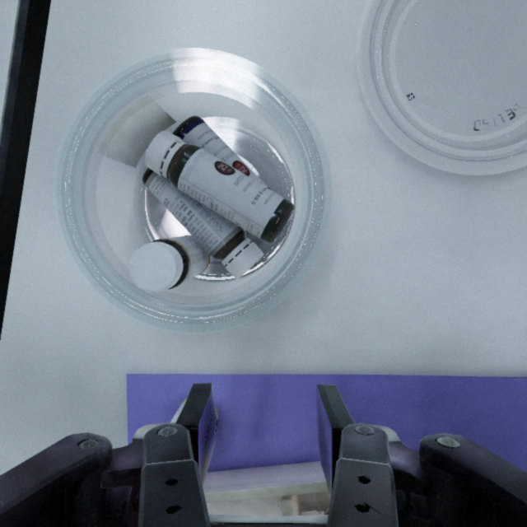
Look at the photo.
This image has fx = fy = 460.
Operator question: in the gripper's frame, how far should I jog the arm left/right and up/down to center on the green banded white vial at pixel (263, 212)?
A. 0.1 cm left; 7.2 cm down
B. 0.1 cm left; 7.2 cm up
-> B
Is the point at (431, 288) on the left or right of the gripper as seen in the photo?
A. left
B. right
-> B
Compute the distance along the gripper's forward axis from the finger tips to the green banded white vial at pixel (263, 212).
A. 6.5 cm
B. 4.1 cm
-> A
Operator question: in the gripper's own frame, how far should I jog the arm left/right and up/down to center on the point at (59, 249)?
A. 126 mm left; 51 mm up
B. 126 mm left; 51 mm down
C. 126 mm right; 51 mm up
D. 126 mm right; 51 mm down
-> A
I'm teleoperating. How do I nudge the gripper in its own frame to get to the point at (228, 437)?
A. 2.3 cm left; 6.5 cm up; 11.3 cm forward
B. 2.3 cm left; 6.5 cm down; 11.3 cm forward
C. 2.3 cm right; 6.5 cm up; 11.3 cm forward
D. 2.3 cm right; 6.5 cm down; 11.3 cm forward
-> B
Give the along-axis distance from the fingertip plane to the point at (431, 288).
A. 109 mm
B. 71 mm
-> A
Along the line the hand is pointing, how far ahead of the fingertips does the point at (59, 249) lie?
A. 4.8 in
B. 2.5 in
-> A
